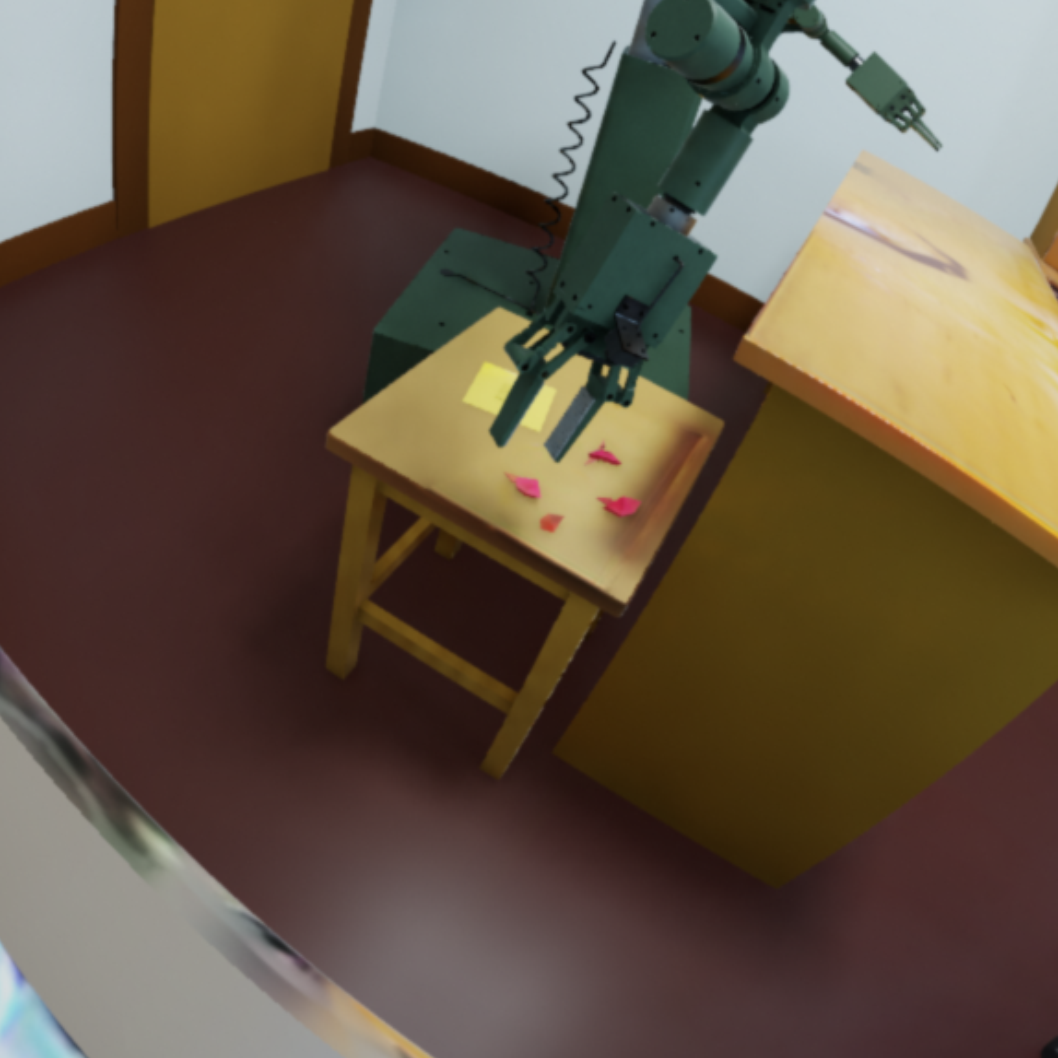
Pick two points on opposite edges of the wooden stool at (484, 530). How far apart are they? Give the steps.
Actual size ~ 36.5 cm
Edge pixels: (326, 442), (626, 609)
Size in pixels = sqrt((626 - 326)**2 + (609 - 442)**2) = 343 px
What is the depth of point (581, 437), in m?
0.90
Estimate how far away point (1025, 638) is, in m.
0.60
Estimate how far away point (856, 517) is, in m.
0.66
